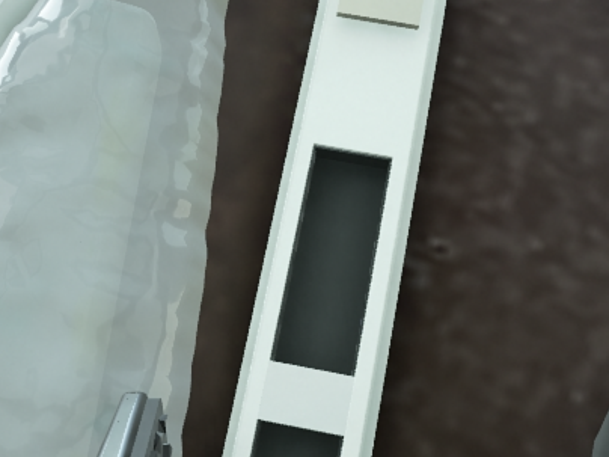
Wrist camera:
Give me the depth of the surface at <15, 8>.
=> 13.7 centimeters.
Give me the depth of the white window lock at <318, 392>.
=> 12.2 centimeters.
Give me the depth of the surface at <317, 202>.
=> 13.8 centimeters.
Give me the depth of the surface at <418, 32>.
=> 14.2 centimeters.
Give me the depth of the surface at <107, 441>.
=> 10.1 centimeters.
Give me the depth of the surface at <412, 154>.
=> 14.9 centimeters.
